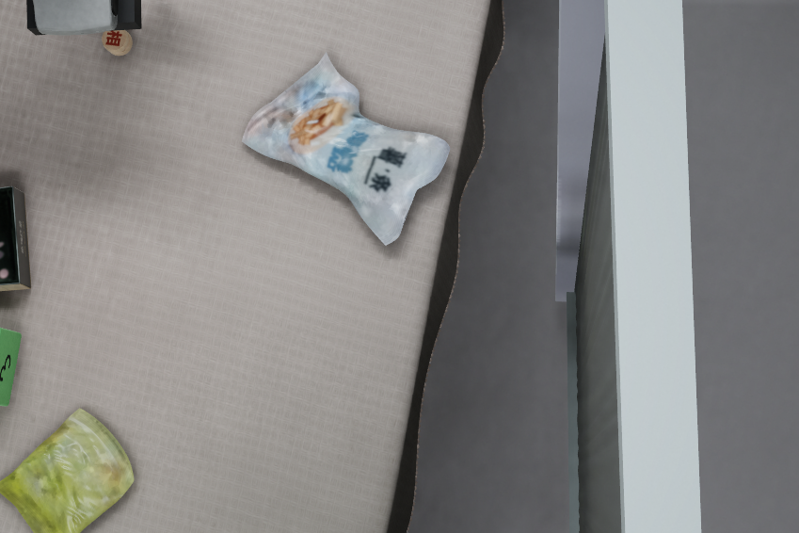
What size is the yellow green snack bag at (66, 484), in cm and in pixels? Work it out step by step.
True size ~ 11.1 cm
Edges: (26, 521), (116, 440)
Size in the image = sqrt((116 - 26)**2 + (521 - 440)**2) = 121 px
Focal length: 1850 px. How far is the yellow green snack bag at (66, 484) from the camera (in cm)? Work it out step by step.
Depth = focal length * true size / size in the image = 1850 * 11.1 / 121 = 169.7 cm
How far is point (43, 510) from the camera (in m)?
1.68
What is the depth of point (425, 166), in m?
1.66
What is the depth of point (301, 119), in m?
1.67
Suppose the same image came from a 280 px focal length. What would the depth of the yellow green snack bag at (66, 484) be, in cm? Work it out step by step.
Depth = focal length * true size / size in the image = 280 * 11.1 / 121 = 25.7 cm
